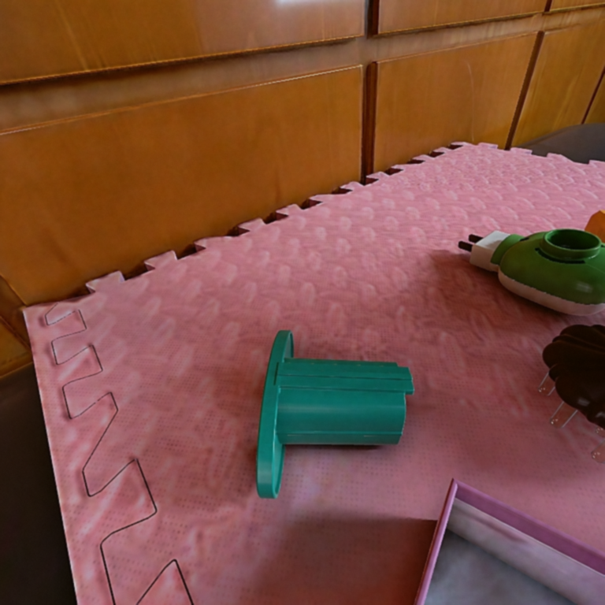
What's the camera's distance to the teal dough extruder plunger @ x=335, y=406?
Depth: 12.3 cm.
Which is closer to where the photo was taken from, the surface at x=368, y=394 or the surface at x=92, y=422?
The nearer one is the surface at x=368, y=394.
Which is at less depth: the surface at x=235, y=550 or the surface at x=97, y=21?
Closer: the surface at x=235, y=550
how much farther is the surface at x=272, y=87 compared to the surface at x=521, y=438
Approximately 14.6 cm.
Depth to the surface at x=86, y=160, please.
Somewhere near 22.9 cm.
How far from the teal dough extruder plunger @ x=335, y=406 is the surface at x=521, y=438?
My estimate is 8.7 cm.
